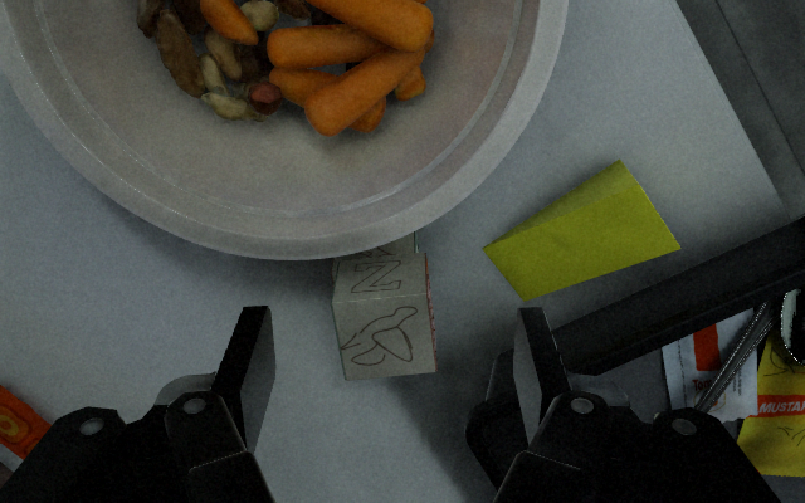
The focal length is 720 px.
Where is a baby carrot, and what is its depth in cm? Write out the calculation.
Location: (320, 110)
Edge pixels: (353, 68), (378, 101)
Size in the image = sqrt((378 - 353)^2 + (101 - 68)^2) = 41 px
Actual size: about 1.3 cm
Distance from the camera = focal length * actual size / size in the image = 720 * 1.3 / 41 = 22.8 cm
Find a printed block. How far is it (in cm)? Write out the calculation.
Location: (393, 322)
Edge pixels: (376, 256), (389, 377)
Size in the image = sqrt((389 - 376)^2 + (377 - 256)^2) = 122 px
Actual size: about 4.1 cm
Distance from the camera = focal length * actual size / size in the image = 720 * 4.1 / 122 = 24.2 cm
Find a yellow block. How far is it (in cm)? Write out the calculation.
Location: (591, 244)
Edge pixels: (552, 203), (599, 276)
Size in the image = sqrt((599 - 552)^2 + (276 - 203)^2) = 87 px
Actual size: about 3.3 cm
Distance from the camera = focal length * actual size / size in the image = 720 * 3.3 / 87 = 27.3 cm
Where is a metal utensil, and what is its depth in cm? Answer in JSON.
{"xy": [733, 361], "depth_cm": 28.9}
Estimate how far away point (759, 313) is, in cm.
28.4
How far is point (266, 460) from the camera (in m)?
0.329
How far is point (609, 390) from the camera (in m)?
0.158
